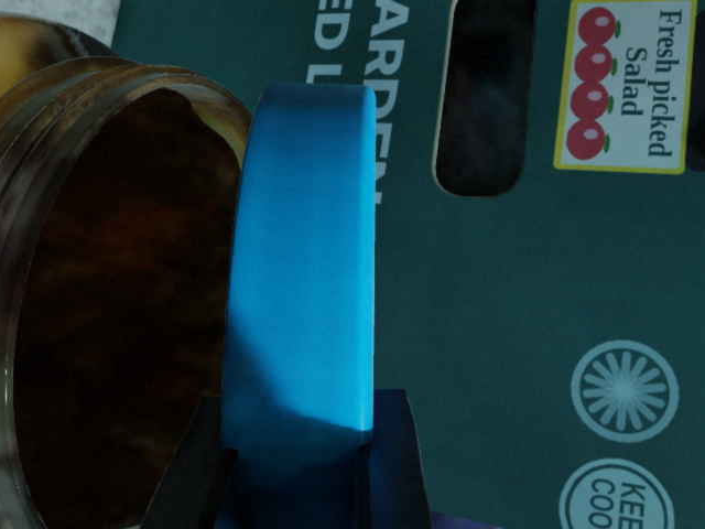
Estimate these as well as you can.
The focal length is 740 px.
- less depth (the spot at (128, 245) vs the blue jar lid located at (273, 411)): the blue jar lid located at (273, 411)
- dist the blue jar lid located at (273, 411) to the spot at (528, 363): 22.0 cm
- depth of the spot at (528, 363): 28.4 cm
- nearest to cam (the spot at (621, 401)|the spot at (91, 381)): the spot at (91, 381)
- the spot at (389, 335) z-depth: 30.2 cm
- sensor-to-spot at (250, 202) distance: 8.6 cm
- the spot at (177, 412) camera range: 16.3 cm
